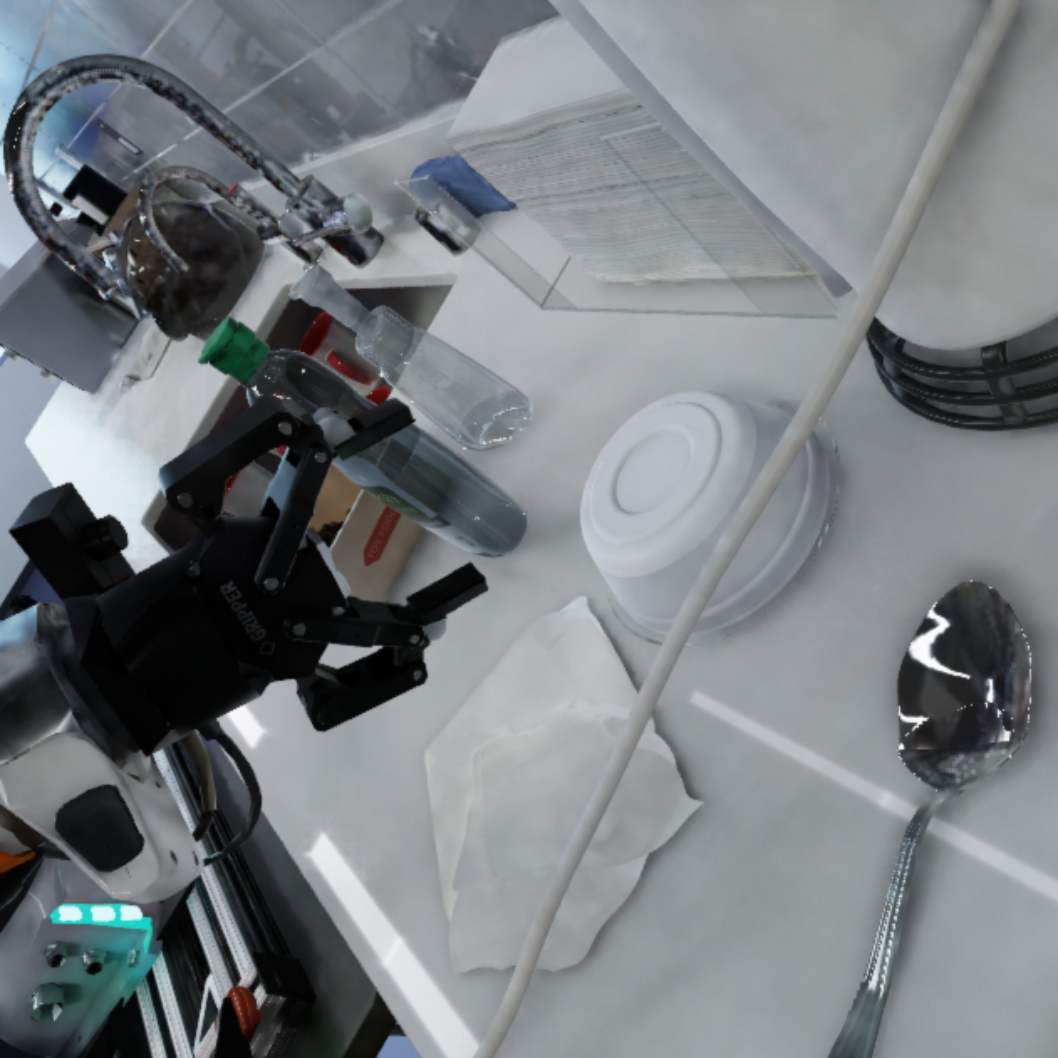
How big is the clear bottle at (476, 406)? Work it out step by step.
Actual size ≈ 10.2 cm
Edges: (407, 354), (516, 437)
Size in the image = √((516 - 407)² + (437 - 354)²) = 137 px
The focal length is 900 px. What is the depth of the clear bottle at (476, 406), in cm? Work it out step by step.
Depth = focal length × actual size / size in the image = 900 × 10.2 / 137 = 67.0 cm
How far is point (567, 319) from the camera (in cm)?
70.7
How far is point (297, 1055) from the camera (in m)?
0.59
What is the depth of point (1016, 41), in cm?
27.4
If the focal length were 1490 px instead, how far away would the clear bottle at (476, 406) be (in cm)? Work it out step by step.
Depth = focal length × actual size / size in the image = 1490 × 10.2 / 137 = 110.9 cm
